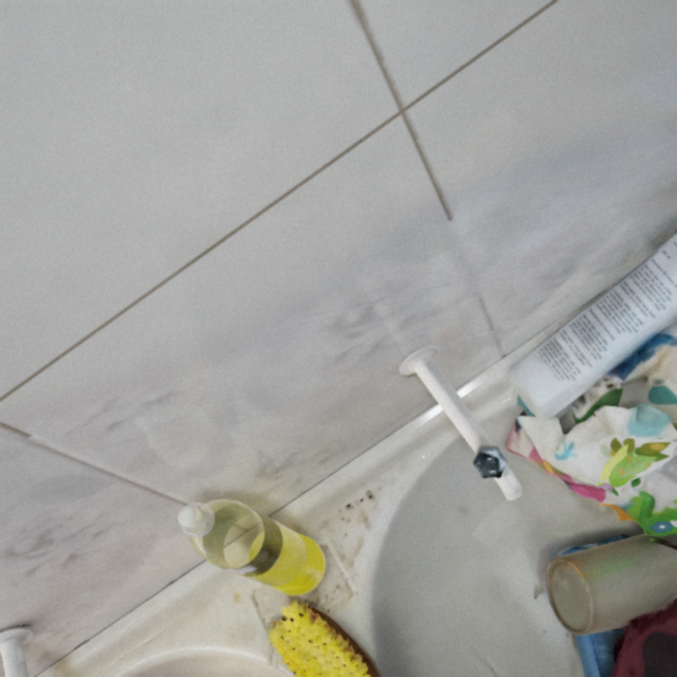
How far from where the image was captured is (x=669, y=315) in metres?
0.72

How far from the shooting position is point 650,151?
655 millimetres

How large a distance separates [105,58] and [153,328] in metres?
0.20

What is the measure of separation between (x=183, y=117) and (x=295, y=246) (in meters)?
0.14

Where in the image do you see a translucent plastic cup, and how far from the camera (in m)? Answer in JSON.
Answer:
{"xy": [636, 569], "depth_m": 0.764}

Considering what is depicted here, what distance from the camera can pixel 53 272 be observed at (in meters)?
0.45

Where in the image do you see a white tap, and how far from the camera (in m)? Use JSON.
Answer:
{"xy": [468, 426], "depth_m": 0.686}

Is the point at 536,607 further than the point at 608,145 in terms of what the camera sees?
Yes

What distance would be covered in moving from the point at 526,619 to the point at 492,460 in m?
0.36

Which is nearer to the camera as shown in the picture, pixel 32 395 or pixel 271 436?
pixel 32 395

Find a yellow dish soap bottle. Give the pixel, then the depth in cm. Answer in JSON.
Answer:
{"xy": [303, 561], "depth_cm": 77.0}

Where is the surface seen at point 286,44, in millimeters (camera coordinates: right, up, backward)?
(-26, 147, -407)

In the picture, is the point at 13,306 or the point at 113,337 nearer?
the point at 13,306

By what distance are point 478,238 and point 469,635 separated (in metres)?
0.48

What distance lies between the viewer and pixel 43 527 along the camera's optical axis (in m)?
0.65

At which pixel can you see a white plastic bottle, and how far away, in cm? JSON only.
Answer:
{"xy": [555, 381], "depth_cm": 76.4}

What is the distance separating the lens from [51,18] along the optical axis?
1.117 ft

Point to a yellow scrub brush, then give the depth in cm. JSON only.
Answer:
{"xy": [299, 642], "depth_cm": 77.6}

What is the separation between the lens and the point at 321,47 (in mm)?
418

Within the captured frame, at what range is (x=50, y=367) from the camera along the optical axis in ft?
1.66

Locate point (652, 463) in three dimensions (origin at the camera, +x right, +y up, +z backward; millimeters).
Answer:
(279, -111, -720)

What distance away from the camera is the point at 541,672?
88.0 centimetres
